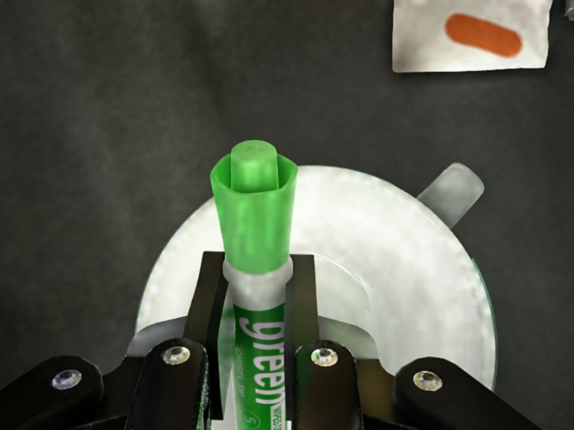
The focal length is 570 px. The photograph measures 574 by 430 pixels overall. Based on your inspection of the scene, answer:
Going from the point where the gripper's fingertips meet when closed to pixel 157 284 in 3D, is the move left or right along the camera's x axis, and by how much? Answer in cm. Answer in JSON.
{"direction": "left", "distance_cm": 3.8}

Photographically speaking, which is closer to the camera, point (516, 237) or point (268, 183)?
point (268, 183)

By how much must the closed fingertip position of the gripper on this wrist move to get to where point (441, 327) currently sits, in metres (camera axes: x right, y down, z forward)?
(0.072, 0.028, 0.084)

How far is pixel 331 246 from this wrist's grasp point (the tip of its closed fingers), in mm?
122

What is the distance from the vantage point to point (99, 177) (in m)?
0.30

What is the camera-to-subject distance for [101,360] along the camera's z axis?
0.906 ft

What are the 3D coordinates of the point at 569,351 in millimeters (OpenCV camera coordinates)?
(137, 66, 275)

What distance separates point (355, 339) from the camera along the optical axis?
12.2 centimetres

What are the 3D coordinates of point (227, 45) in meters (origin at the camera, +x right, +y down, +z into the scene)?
(-0.033, -0.094, 0.313)

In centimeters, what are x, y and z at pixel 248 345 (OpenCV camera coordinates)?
(-1.0, 3.3, 14.4)

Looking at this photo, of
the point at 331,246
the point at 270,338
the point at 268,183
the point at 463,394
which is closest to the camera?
the point at 463,394

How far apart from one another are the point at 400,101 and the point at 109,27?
167mm

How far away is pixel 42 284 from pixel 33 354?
34 mm

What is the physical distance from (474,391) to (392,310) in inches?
6.67

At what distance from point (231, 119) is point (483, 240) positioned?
145mm

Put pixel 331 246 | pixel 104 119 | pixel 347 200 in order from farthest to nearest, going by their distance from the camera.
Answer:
1. pixel 104 119
2. pixel 331 246
3. pixel 347 200

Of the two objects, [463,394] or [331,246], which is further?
[331,246]

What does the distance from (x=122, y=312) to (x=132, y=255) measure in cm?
2.9

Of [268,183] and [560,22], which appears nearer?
[268,183]

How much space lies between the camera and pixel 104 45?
1.031 feet

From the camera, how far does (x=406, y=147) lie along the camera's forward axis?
0.982ft

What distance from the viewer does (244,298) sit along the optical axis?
13.4 cm

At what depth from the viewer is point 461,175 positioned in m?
0.22

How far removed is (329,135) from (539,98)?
4.54 inches

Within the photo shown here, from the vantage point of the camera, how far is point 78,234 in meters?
0.29

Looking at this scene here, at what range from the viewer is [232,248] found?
0.13m

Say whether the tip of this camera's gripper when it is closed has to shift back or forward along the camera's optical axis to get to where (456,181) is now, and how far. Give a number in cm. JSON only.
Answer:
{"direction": "forward", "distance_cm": 6.2}
